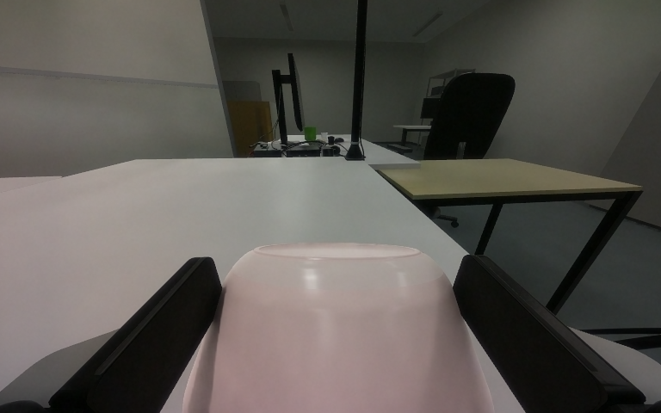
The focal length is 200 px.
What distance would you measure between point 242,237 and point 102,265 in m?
0.133

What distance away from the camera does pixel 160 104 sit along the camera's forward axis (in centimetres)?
95.4

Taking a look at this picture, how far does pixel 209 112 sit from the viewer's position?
3.562ft

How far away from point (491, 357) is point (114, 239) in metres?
0.366

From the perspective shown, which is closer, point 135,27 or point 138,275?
point 138,275

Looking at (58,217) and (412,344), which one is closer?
(412,344)

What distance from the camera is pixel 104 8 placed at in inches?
30.32

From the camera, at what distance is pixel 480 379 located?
0.197ft

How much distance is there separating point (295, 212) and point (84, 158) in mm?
1176

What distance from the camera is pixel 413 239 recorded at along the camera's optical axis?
245 millimetres

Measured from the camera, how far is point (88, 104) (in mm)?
819

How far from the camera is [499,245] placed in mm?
1506

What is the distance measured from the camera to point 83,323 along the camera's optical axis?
0.145m

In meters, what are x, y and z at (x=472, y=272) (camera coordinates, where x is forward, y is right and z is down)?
(0.063, 0.045, 0.021)

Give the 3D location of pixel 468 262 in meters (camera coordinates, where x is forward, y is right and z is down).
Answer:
(0.065, 0.045, 0.018)

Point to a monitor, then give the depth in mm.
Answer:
(300, 126), 1014 mm

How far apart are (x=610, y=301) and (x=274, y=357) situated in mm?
1874

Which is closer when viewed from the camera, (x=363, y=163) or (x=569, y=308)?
(x=363, y=163)
